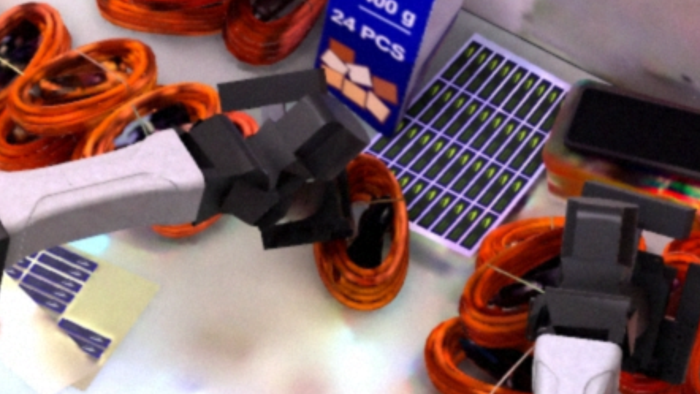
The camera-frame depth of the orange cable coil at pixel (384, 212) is 9.0 feet.
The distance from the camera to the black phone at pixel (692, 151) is 8.9 feet.
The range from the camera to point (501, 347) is 8.7 feet.
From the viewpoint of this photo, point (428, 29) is 8.9 feet away.
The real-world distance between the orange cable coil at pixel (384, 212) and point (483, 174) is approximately 0.4 feet.
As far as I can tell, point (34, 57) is 9.4 feet from the camera.
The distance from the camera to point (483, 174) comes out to 9.2 feet.
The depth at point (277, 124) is 8.3 feet.
